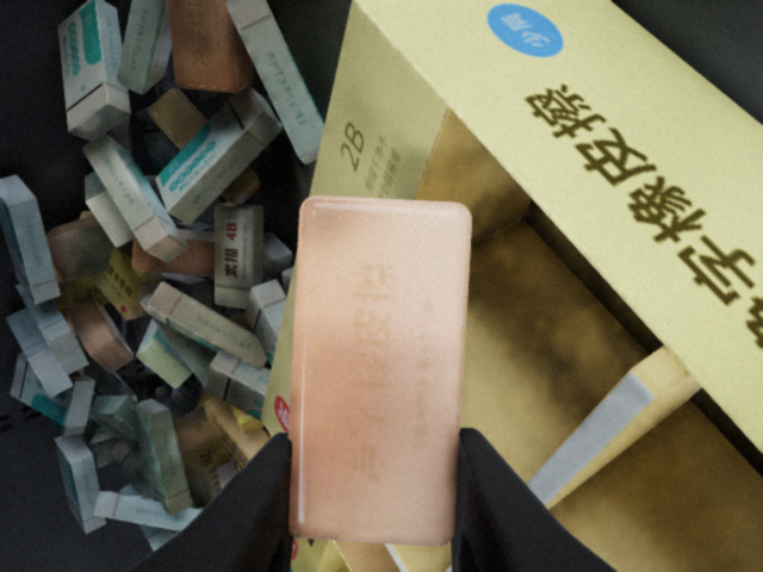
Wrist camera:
the loose eraser near (246,118) offset from gripper (L/R) ... Left by 53 millimetres
fingertips to the loose eraser near (246,118) along approach axis ... 185 millimetres
